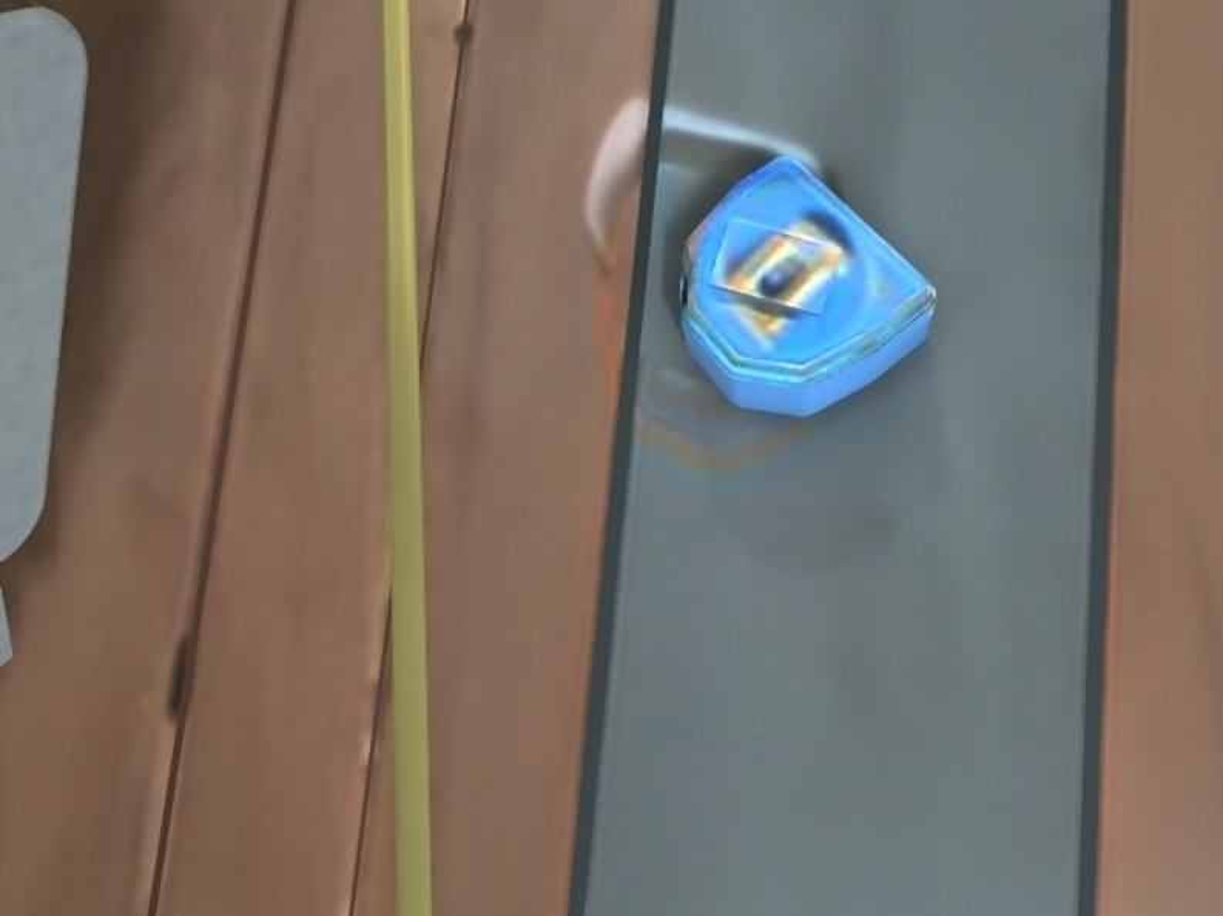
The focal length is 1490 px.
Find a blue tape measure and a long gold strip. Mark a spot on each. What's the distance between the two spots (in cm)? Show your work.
Blue tape measure: pixel (768, 344), depth ≈ 39.1 cm
Long gold strip: pixel (412, 560), depth ≈ 41.2 cm
Difference in the image plane ≈ 11.4 cm
Depth difference = 41.2 - 39.1 = 2.1 cm
Straight-line distance = √(difference in the image plane² + depth difference²) = √(11.4² + 2.1²) = 11.6 cm
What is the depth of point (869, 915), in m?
0.393
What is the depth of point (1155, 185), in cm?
43.2
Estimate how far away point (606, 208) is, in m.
0.434
